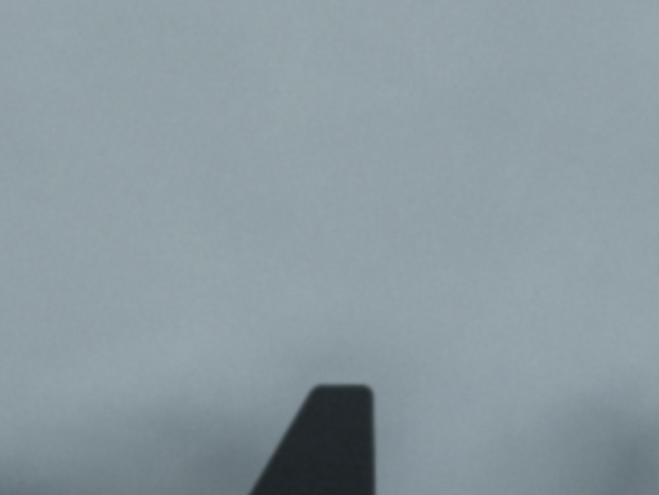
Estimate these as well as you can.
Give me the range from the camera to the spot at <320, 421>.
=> 7.8cm
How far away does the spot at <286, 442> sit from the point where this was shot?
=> 7.6cm
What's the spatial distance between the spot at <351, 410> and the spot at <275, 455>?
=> 0.7cm
